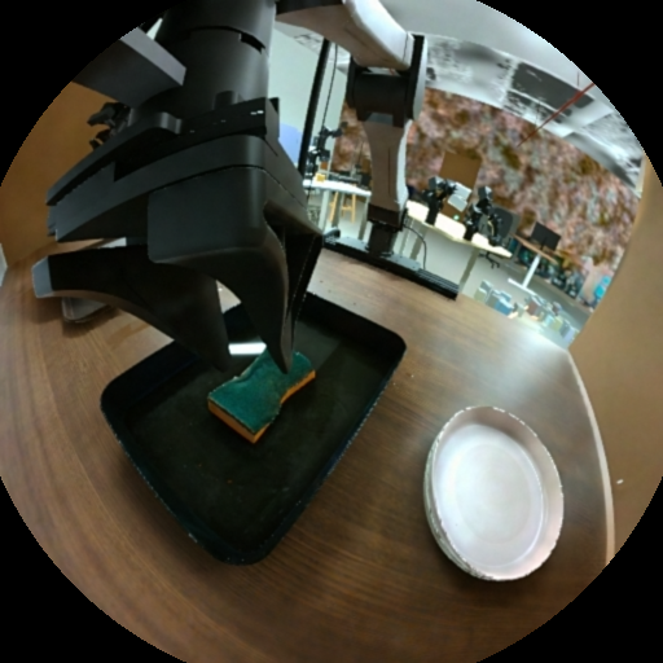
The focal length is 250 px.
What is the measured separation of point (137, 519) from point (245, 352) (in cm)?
19.9

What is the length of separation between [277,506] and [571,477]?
1.204 feet

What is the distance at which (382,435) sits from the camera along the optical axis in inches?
8.69

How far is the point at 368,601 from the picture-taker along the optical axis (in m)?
0.100

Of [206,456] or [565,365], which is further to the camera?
[565,365]

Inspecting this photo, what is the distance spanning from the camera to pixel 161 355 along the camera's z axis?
19.5 cm

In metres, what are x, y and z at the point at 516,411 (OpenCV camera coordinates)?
(0.254, 0.110, 0.266)

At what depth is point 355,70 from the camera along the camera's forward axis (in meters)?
0.186

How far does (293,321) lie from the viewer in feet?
0.447

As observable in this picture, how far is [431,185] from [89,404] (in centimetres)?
159.5

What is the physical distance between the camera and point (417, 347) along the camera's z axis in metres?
0.338

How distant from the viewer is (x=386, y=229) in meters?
0.493

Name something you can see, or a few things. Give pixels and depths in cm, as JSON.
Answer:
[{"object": "pale pink plate", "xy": [506, 510], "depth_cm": 15.0}]

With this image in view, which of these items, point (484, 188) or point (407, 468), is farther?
point (484, 188)

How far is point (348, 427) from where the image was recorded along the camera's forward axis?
0.210 meters

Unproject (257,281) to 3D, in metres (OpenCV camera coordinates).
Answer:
(-0.019, -0.013, 0.061)

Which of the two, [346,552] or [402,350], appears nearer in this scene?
[346,552]

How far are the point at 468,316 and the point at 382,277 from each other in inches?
7.64
